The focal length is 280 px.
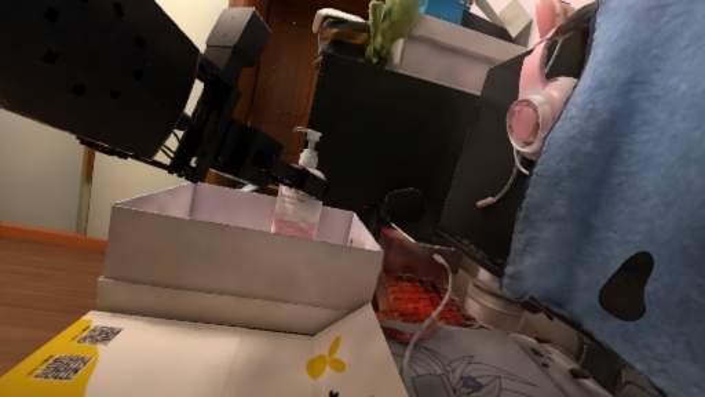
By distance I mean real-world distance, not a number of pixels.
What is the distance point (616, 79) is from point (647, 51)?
29 mm

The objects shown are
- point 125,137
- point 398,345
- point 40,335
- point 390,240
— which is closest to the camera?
point 125,137

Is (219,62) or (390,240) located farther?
(390,240)

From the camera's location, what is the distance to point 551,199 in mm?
275

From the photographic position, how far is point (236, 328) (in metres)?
0.294

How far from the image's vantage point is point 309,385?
245 millimetres

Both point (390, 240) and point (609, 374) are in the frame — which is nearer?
point (609, 374)

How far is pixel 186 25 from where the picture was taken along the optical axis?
5.294 feet

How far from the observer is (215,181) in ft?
5.824

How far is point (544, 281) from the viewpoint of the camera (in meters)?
0.288

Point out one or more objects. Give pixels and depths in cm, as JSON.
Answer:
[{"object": "white open shoebox", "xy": [252, 261], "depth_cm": 29.3}, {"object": "pink headset", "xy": [522, 133], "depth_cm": 33.5}]

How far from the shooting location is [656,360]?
0.699 ft

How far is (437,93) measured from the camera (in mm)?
571

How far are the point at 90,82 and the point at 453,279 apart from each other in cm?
64.0

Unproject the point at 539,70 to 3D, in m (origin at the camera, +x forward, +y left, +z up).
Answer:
(0.315, -0.207, 0.141)

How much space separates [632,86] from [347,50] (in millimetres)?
460

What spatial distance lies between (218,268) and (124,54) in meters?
0.211

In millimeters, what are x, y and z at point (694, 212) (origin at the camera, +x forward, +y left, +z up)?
(207, -249, -11)
